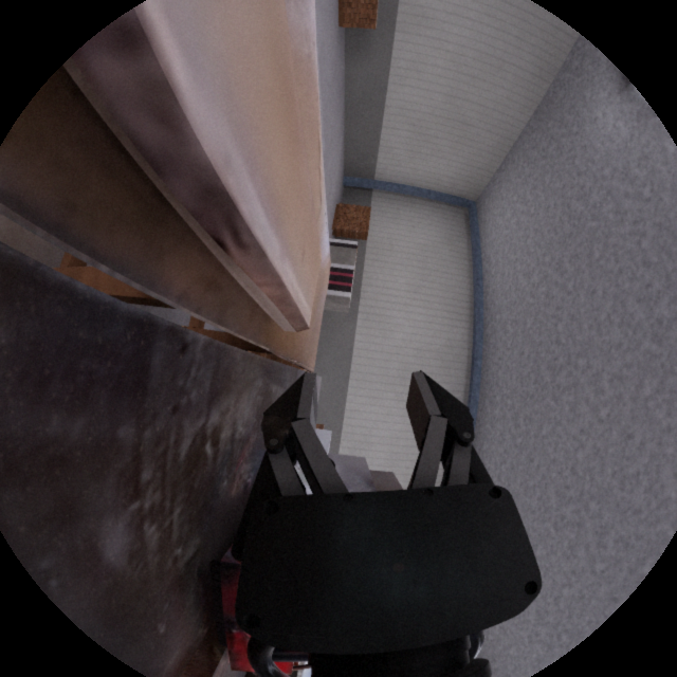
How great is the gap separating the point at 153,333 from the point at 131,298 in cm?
35.0

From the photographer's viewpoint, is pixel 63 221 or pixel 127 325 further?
pixel 127 325

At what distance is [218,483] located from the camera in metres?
0.261

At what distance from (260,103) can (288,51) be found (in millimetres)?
67

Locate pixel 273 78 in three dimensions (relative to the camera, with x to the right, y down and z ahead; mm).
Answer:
(-40, -161, 107)

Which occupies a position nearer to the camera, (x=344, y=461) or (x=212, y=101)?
(x=212, y=101)

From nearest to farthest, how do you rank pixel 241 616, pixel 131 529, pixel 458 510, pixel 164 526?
pixel 241 616 < pixel 458 510 < pixel 131 529 < pixel 164 526

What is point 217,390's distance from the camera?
0.254 m

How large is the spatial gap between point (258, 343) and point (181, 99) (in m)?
0.358

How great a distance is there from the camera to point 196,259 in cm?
19.4

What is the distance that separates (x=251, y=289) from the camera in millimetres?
251

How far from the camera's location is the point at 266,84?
102 millimetres

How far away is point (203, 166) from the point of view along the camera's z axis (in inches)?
3.40

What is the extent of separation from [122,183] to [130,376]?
0.368ft

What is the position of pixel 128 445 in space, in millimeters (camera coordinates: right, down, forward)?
(-131, 67, 122)

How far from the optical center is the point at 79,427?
84 millimetres

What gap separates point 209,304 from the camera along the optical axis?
0.759ft

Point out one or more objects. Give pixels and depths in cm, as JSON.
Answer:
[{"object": "wooden plank", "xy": [224, 99], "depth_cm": 7.6}]
